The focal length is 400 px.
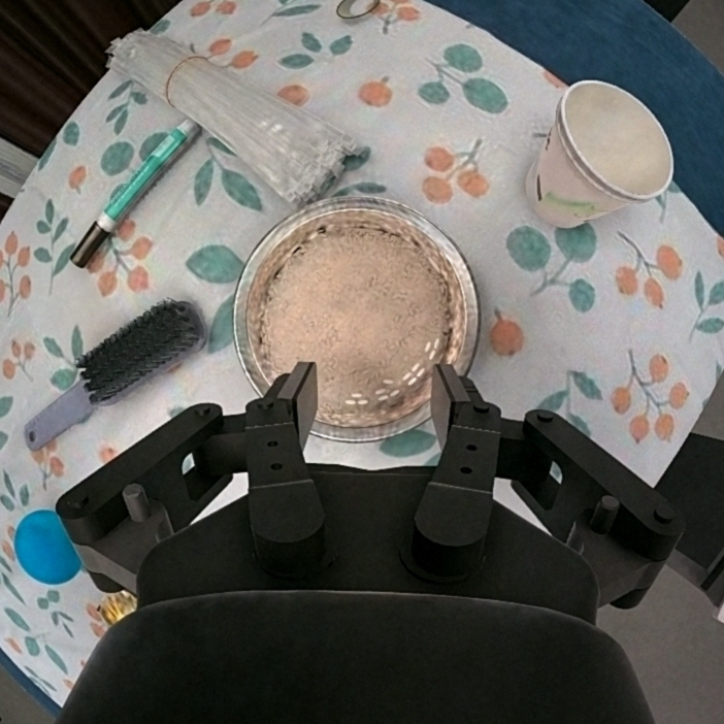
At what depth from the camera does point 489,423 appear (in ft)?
0.34

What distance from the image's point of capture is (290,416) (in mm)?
119

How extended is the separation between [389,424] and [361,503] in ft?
0.43

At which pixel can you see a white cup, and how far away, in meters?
(568, 204), 0.197 meters

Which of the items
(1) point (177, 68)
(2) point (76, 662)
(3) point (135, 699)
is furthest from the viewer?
(2) point (76, 662)

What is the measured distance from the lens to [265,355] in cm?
21.8

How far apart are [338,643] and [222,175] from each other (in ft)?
0.94

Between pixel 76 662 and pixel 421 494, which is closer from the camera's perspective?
pixel 421 494

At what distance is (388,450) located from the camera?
24.5 centimetres

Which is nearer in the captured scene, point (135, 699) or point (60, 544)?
point (135, 699)

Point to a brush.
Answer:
(162, 332)

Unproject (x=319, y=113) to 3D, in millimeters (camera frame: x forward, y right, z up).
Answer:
(241, -30, 175)

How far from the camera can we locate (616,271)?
9.31 inches

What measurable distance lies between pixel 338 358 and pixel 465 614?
0.20m

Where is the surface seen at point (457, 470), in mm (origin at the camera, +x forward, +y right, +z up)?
(76, 19, -22)

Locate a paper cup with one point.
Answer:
[631, 134]

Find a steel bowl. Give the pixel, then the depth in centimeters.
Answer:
(285, 243), 21.1 centimeters

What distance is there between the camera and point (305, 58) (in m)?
0.24

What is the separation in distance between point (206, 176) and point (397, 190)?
135 millimetres

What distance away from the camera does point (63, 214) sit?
250mm

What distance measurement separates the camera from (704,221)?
232 millimetres
